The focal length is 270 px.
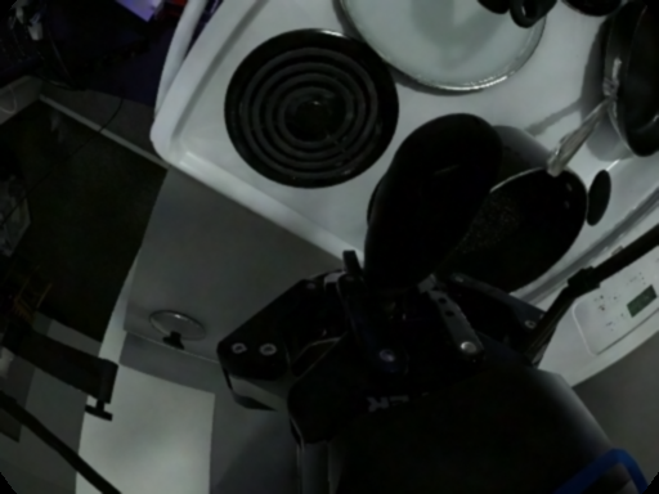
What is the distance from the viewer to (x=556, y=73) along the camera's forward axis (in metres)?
0.212

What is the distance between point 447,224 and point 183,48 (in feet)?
1.110

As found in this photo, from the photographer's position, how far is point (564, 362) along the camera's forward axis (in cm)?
28.3

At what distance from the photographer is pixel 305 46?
221 mm

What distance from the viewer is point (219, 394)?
28.04 inches

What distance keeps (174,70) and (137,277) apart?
0.388m

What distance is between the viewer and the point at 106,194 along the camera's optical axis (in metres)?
1.294

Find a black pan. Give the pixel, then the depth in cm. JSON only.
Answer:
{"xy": [429, 211], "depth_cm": 7.0}

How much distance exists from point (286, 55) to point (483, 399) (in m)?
0.274

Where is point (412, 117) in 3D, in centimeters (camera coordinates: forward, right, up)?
(27.5, 9.3, 14.5)

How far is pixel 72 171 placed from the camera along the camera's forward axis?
3.697 feet

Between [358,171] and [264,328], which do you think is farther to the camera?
[358,171]

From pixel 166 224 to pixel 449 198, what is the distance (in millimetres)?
398

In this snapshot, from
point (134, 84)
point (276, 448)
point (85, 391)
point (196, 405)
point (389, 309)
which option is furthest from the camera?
point (276, 448)

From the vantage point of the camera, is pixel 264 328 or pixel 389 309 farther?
pixel 389 309

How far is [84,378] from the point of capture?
0.627 feet

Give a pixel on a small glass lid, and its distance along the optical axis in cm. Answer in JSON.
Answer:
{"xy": [180, 332], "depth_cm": 56.2}

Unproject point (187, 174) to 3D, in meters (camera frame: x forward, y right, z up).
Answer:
(0.294, -0.172, 0.088)

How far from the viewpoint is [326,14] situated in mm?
191
